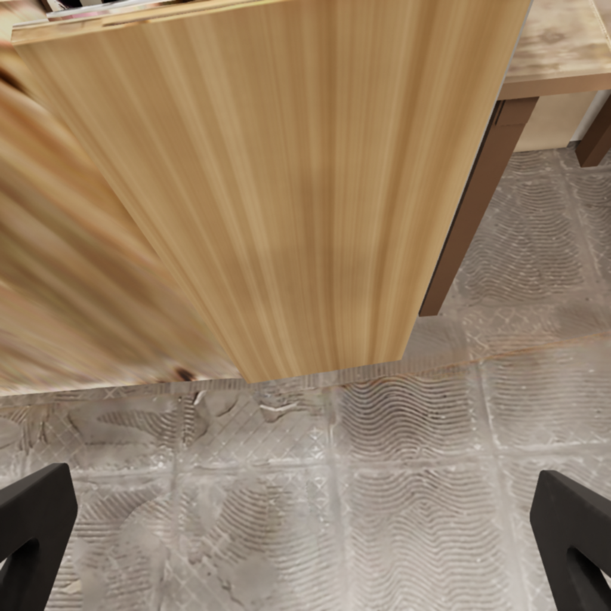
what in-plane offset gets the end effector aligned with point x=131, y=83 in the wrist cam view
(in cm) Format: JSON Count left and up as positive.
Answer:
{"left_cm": 13.0, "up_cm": 8.6}
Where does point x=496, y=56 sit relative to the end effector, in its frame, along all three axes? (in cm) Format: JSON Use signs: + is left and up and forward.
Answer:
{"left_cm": -14.6, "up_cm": 10.6, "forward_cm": 35.1}
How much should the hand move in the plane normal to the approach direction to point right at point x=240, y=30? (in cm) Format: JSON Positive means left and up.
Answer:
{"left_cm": 4.7, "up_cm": 11.9}
